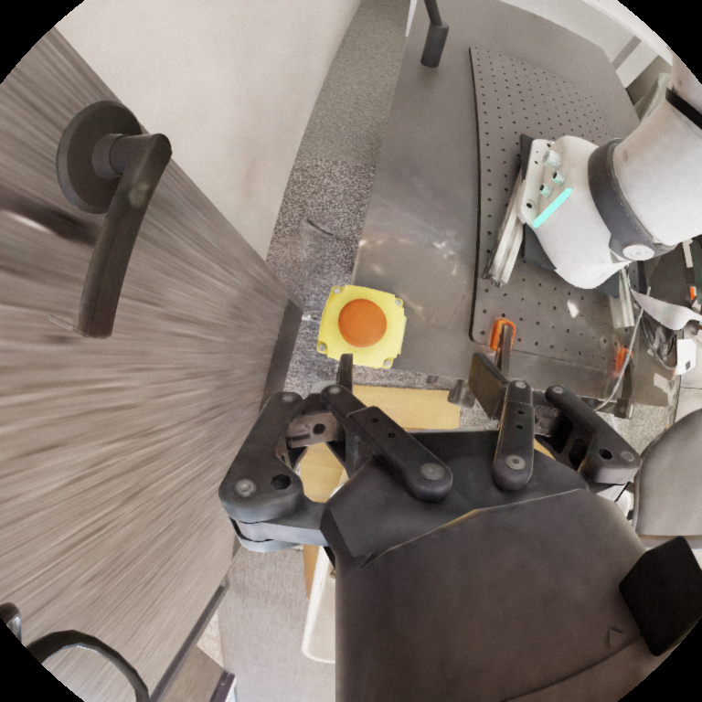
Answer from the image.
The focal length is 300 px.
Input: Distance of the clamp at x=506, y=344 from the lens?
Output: ~304 millimeters
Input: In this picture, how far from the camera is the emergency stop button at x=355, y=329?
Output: ~243 millimeters
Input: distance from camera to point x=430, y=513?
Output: ~68 millimeters
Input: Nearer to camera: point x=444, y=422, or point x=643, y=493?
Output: Point x=643, y=493
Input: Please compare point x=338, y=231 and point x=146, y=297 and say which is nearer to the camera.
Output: Point x=146, y=297
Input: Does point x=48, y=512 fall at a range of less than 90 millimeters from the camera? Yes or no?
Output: No
